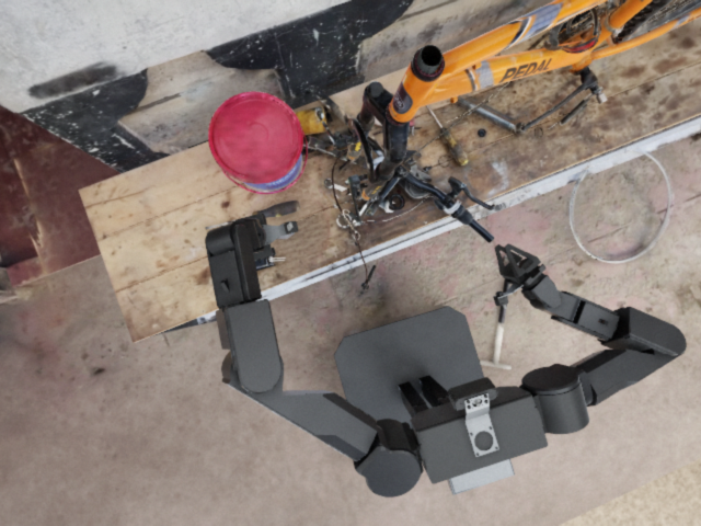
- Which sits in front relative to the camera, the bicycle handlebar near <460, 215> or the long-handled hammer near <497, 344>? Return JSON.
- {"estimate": "bicycle handlebar"}
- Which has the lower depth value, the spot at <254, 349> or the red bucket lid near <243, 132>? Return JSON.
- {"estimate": "spot at <254, 349>"}
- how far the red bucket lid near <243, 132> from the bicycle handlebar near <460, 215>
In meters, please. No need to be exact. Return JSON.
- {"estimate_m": 0.58}
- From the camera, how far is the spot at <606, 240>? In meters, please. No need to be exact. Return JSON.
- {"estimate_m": 2.08}
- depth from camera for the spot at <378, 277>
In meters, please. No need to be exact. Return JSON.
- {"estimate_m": 2.04}
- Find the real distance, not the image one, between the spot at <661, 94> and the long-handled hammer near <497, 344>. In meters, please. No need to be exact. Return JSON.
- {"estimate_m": 1.24}
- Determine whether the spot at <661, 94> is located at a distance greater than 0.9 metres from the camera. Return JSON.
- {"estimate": true}
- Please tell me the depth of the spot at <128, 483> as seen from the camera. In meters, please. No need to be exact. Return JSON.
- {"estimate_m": 1.93}
